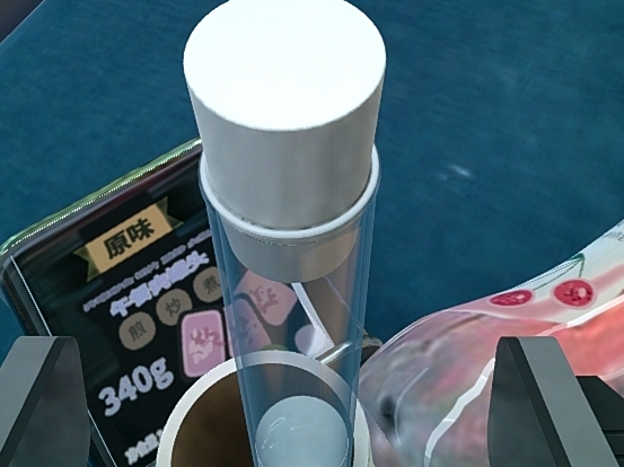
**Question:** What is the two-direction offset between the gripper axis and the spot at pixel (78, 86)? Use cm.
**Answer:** The sideways and vertical offset from the gripper's axis to the spot at pixel (78, 86) is 10.1 centimetres to the left and 4.3 centimetres down.

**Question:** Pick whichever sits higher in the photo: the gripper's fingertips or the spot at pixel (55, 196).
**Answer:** The spot at pixel (55, 196) is higher in the photo.

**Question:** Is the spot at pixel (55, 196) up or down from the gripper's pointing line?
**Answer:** Go down.

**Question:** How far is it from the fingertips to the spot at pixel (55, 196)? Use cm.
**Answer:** Something like 25.1 centimetres.

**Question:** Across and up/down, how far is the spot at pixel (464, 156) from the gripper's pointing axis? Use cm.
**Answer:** Move the gripper 6.6 centimetres to the right and 5.4 centimetres down.

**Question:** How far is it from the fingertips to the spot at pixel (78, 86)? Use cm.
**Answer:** Something like 29.1 centimetres.

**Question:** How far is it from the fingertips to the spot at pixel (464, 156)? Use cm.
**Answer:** Something like 23.2 centimetres.

